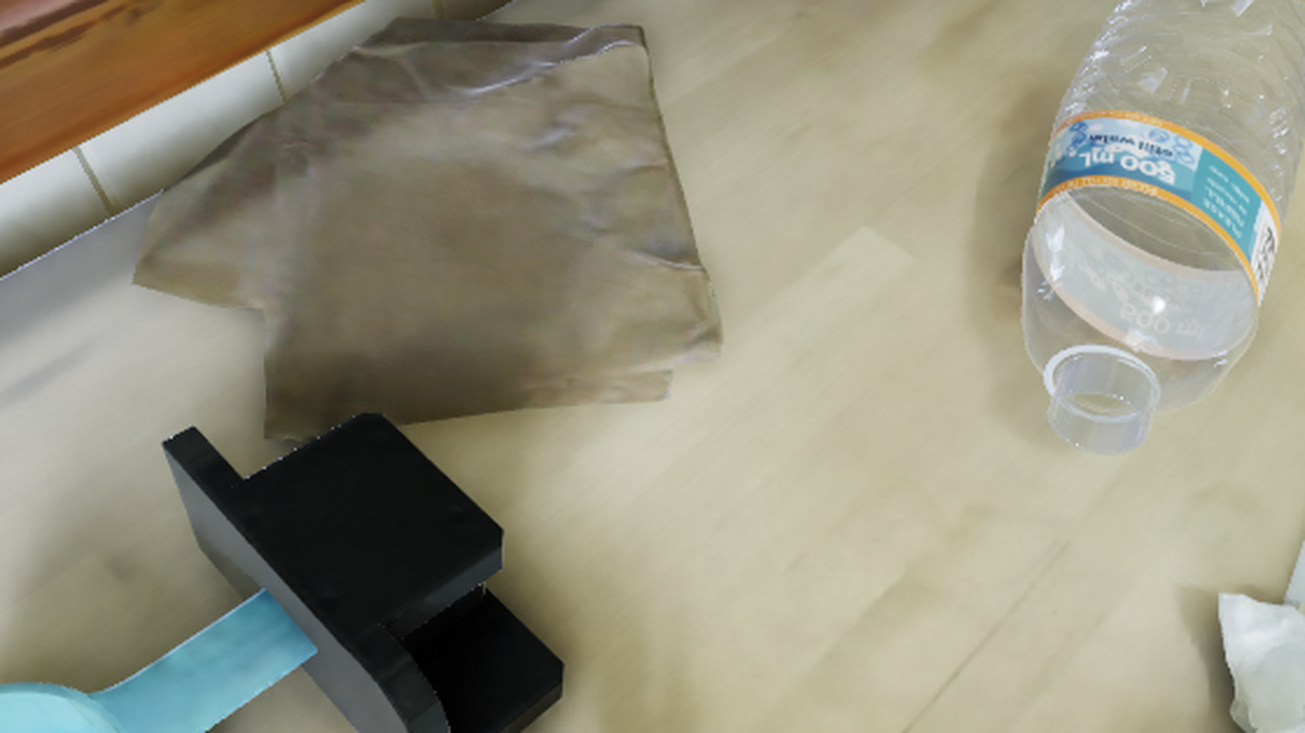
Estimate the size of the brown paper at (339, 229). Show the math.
Real span: about 18.5 cm
Endpoints: (137, 252), (683, 191)
Apparent span = sqrt((683 - 137)^2 + (252 - 191)^2) = 549 px
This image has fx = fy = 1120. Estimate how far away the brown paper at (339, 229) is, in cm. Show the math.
Depth = focal length * real span / apparent span = 1120 * 18.5 / 549 = 37.7 cm
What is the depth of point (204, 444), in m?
0.270
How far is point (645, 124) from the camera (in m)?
0.412
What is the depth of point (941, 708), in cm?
28.3
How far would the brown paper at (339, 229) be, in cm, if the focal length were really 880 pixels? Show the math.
Depth = focal length * real span / apparent span = 880 * 18.5 / 549 = 29.7 cm
